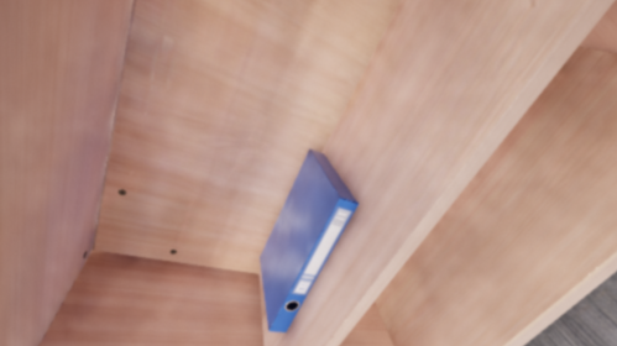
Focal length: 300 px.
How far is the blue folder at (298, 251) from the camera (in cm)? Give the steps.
Real span ≈ 33.3 cm
Edge pixels: (267, 321), (336, 171)
Apparent span = √((336 - 267)² + (321 - 171)²) = 165 px
Depth = focal length · real span / apparent span = 300 · 33.3 / 165 = 60.5 cm
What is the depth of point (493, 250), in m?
0.695
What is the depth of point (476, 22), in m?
0.365
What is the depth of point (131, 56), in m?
0.490
